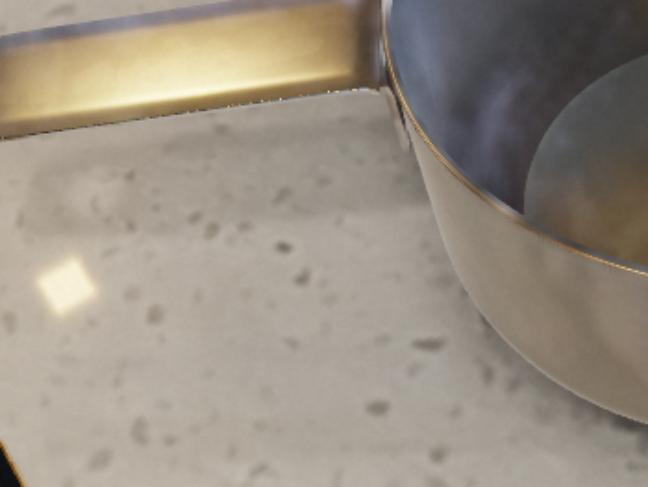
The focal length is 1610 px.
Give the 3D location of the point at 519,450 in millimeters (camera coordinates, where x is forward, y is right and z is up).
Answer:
(213, 26, -28)

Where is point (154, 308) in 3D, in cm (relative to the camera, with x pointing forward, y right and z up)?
(23.5, -2.5, -0.9)

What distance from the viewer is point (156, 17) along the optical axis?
20.8 centimetres

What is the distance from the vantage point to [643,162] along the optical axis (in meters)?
0.233

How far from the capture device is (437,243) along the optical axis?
0.233m

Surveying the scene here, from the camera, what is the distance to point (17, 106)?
206 millimetres

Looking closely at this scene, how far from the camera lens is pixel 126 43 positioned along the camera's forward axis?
0.207 meters

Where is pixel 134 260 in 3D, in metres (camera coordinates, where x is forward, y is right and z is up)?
(0.240, -0.028, -0.002)

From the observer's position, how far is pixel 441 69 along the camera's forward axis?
22.5cm

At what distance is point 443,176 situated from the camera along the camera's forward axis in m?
0.188

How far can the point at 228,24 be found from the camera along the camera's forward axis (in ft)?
0.671

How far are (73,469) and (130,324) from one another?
0.023 m

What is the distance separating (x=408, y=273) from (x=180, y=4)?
0.067 metres

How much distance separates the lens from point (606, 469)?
0.686ft

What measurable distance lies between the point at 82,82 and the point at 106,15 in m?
0.066
